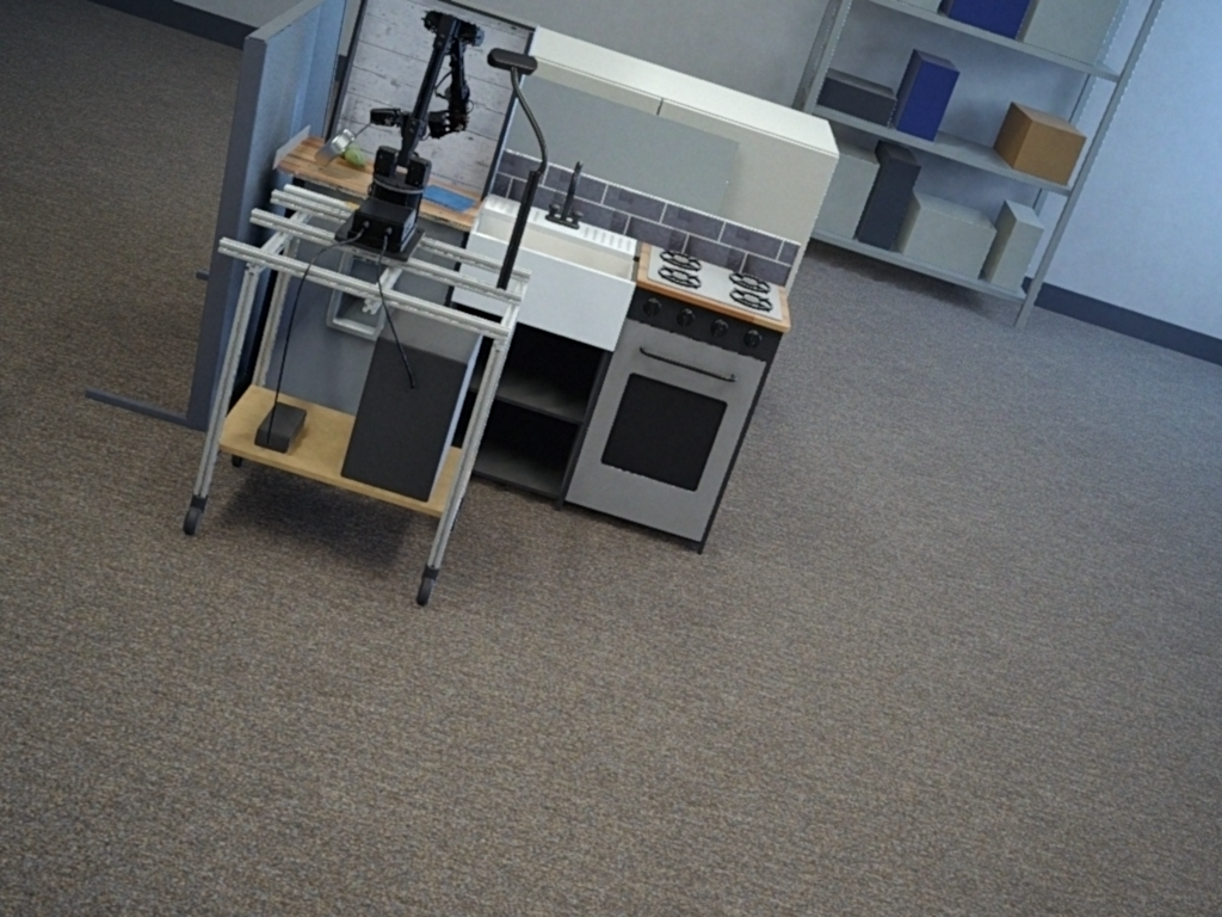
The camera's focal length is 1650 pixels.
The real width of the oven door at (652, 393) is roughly 0.29 m.
